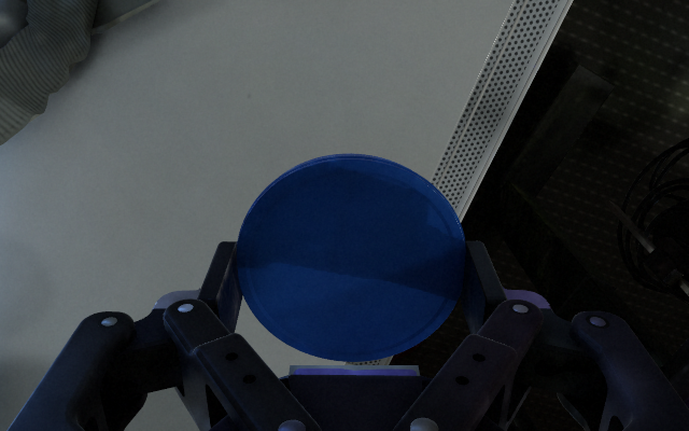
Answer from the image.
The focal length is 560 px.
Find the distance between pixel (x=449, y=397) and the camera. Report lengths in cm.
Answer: 11.6
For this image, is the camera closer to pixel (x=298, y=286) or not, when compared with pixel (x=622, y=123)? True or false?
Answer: true
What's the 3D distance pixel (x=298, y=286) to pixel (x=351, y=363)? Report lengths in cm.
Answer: 48.8
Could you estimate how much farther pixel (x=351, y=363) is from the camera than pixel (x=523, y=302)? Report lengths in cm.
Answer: 50.4
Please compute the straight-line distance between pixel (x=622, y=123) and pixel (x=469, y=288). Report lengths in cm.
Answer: 117.3
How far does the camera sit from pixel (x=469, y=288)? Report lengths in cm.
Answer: 18.2
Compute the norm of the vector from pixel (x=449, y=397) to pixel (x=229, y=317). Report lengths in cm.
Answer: 8.2
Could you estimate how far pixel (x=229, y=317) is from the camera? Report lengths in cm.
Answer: 17.4
